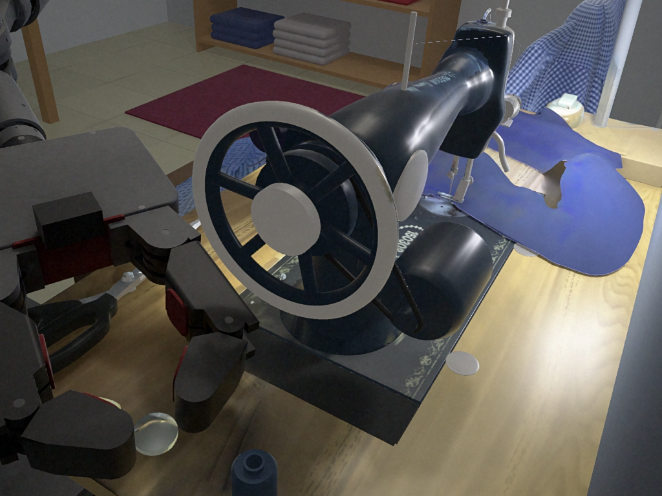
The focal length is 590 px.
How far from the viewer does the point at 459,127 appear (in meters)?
0.598

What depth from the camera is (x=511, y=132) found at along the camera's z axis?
79.6 centimetres

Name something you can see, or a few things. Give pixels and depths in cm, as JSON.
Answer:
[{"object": "blue fabric", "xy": [588, 237], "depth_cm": 60.8}, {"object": "sewing machine hand wheel", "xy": [322, 193], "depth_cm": 33.1}, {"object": "scissors", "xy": [59, 323], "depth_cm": 44.8}]

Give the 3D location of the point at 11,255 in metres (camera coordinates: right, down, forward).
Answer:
(-0.218, 0.005, 0.402)

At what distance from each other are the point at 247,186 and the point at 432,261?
0.422ft

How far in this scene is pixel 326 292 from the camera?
1.219ft

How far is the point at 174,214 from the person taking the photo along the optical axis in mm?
460

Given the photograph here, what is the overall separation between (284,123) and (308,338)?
20.7 cm

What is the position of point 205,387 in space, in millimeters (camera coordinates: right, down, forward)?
(-76, 85, 359)

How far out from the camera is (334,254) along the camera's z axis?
1.407ft

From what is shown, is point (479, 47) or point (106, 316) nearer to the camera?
point (106, 316)

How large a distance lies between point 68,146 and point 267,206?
0.245 meters

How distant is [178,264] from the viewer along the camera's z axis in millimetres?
423

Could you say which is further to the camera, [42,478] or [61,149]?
[42,478]

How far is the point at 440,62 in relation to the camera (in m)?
0.571

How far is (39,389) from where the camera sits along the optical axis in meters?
0.356

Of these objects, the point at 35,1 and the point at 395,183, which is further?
the point at 35,1
